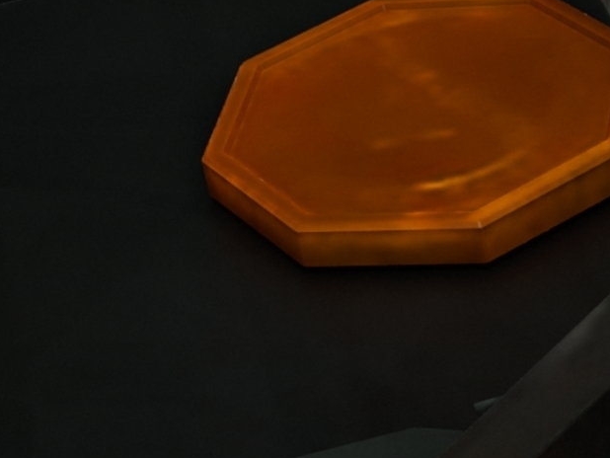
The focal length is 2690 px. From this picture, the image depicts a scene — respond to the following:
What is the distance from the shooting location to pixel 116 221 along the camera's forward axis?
397 mm

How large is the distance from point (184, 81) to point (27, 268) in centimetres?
5.2

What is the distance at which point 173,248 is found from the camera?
0.388m

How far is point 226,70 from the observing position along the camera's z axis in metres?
0.428

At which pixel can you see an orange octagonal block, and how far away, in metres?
[377, 99], 0.398 metres

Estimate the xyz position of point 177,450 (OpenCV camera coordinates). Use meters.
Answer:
(-0.017, 0.029, 0.348)

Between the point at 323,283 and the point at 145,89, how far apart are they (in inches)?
2.65

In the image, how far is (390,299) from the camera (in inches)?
14.48

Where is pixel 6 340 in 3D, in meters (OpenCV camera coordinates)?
(-0.042, 0.016, 0.376)

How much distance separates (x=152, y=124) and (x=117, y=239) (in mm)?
31

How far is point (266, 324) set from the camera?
36.8 cm

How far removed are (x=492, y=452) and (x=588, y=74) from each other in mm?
123

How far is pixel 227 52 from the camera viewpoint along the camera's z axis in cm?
43.2

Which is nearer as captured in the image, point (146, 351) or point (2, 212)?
point (146, 351)

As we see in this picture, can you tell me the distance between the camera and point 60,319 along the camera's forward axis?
0.378 meters

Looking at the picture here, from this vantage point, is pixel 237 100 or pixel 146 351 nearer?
pixel 146 351

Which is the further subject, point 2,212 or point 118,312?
point 2,212

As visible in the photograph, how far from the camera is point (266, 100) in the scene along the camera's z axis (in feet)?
1.325
